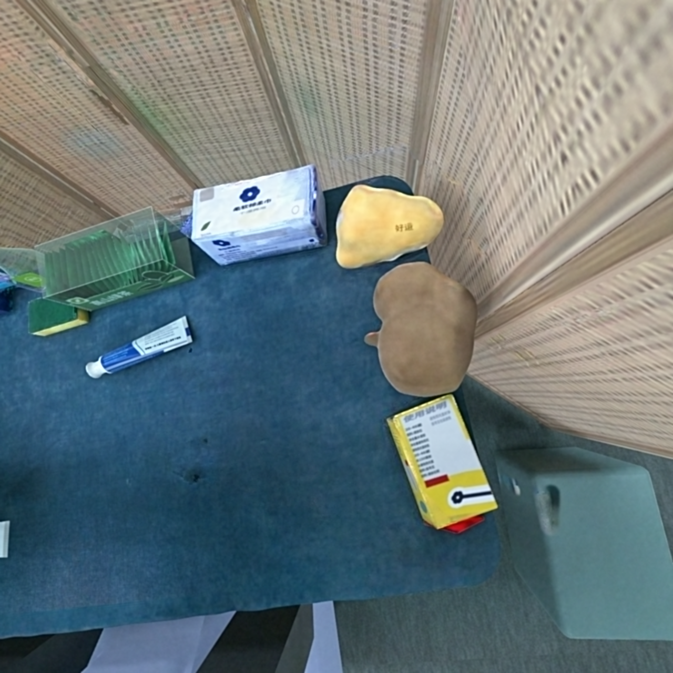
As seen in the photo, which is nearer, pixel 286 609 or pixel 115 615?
pixel 115 615

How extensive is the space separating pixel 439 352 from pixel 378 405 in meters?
0.154

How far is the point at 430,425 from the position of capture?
1.478 ft

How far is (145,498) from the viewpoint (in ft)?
1.779

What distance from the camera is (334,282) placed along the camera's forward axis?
56.1 cm

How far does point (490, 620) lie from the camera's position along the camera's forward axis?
1.057m

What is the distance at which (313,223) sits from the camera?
1.626 feet

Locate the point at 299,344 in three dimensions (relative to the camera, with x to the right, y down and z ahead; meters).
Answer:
(-0.067, 0.015, 0.549)

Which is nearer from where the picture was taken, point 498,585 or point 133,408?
point 133,408

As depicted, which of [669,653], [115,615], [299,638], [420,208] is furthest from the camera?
[669,653]

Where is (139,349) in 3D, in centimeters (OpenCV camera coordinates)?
(-37.4, 2.5, 56.6)

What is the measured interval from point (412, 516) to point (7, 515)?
0.766 metres

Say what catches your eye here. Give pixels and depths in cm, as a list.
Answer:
- yellow package [429, 436]: 44.8 cm
- green tea box [90, 267]: 53.1 cm

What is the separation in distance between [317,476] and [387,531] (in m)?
0.137

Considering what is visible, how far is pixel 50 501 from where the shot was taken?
1.866ft

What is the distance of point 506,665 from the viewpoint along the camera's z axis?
1.028 meters

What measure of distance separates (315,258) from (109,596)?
2.302ft

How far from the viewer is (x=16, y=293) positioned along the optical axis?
66.7 cm
